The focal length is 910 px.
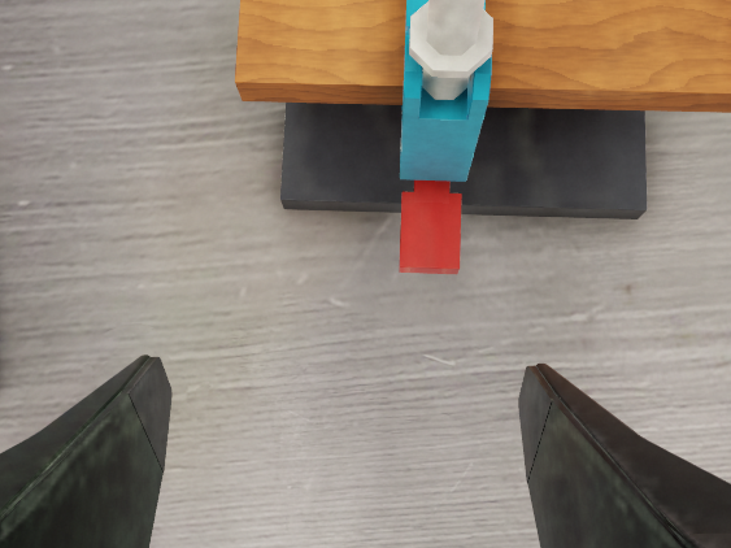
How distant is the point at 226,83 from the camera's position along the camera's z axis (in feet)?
1.33

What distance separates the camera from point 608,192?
37.5 cm

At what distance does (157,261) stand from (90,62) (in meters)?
0.10

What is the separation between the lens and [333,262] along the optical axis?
386 millimetres

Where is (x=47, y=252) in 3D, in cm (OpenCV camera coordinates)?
(-13.6, -0.9, 39.0)

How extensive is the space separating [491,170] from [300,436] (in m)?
0.14

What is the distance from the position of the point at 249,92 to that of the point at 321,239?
0.12 m

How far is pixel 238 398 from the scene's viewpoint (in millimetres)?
375

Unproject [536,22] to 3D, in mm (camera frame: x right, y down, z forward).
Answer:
(49, -72, 266)

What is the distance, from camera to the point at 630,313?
37.9cm

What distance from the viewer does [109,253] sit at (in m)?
0.39

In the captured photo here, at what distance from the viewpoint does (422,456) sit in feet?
1.21

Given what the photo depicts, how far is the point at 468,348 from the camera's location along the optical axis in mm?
377

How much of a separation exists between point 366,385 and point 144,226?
0.12 meters

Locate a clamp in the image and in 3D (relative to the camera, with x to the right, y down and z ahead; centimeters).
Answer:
(466, 30), at (2.3, -5.5, 21.0)
